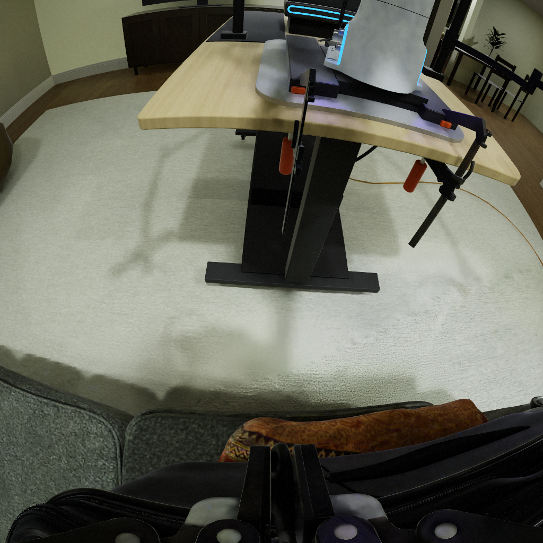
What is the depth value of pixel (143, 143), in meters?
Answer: 1.476 meters.
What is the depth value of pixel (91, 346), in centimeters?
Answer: 83.8 centimeters.
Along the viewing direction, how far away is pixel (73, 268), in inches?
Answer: 39.1 inches.
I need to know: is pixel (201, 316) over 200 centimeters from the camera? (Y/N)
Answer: N.
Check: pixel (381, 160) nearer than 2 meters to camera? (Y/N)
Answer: Y.
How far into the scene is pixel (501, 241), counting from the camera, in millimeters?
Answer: 1321 millimeters.
